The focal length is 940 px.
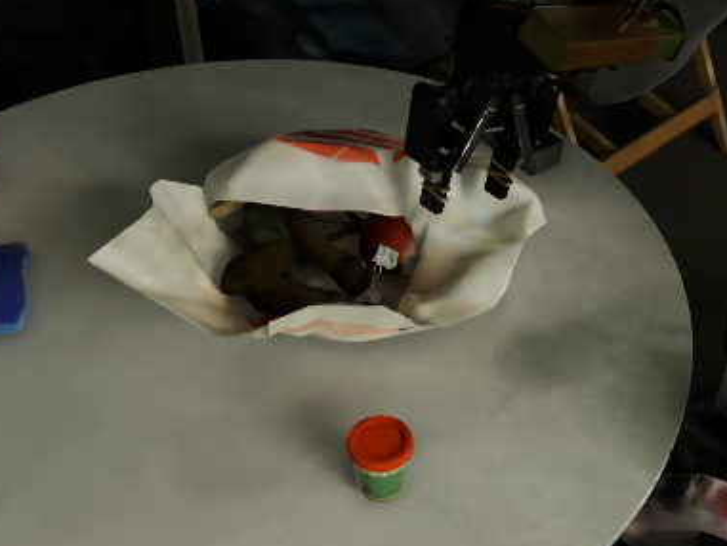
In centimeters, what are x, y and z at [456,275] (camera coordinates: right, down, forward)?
(8.5, 0.3, 84.2)

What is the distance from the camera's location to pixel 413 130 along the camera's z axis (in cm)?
69.9

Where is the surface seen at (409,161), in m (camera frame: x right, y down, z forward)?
(0.044, -0.104, 0.879)

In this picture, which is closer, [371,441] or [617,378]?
[371,441]

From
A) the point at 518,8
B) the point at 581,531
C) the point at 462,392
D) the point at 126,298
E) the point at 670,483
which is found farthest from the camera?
the point at 126,298

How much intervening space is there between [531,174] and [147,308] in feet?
1.480

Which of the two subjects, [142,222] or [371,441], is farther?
[142,222]

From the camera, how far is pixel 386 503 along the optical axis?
737mm

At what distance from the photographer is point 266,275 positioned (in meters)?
0.872

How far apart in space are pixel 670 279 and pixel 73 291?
59.3 centimetres

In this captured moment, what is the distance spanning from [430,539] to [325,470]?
107 mm

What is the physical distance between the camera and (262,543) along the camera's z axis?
71.4cm

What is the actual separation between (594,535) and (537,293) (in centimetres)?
28.1

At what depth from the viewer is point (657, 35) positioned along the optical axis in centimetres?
64.9

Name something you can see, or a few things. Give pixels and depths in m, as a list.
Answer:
- brown moose toy (266, 268): 0.878 m

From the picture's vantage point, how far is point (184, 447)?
0.787 meters

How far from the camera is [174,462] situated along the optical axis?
776 mm

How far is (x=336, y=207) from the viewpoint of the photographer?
2.942 feet
